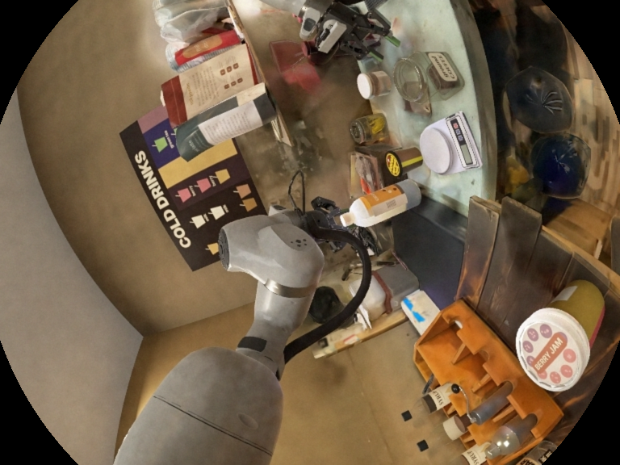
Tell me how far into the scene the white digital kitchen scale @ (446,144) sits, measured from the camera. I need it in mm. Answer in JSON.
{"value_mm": 491}
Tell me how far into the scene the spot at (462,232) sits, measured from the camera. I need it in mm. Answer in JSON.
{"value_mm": 517}
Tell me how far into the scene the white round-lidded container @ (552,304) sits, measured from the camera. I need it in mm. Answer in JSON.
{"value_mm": 168}
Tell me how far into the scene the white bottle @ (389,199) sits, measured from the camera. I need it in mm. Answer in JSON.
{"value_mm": 549}
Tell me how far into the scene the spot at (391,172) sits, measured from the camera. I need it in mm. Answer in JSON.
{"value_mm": 728}
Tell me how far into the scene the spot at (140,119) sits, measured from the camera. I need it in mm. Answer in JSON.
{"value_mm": 667}
